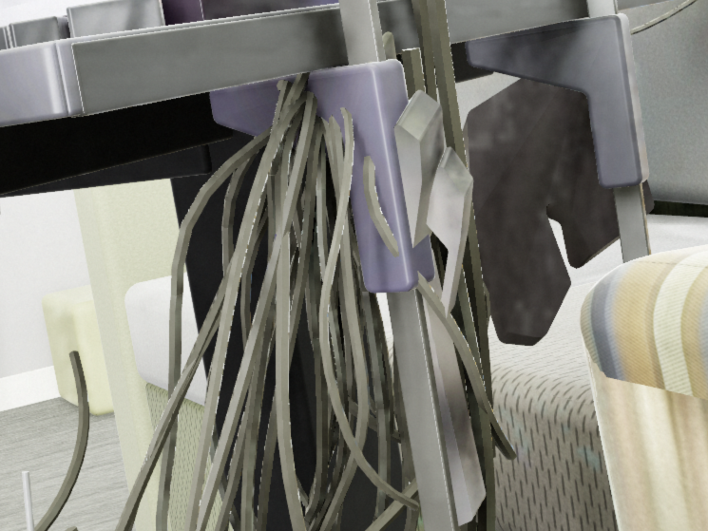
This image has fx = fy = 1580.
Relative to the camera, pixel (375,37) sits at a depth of 22.3 in.
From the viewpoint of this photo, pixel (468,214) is 22.6 in away.
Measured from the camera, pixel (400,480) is 31.9 in away.
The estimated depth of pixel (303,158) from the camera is 22.3 in.
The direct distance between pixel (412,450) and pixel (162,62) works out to 7.5 in.
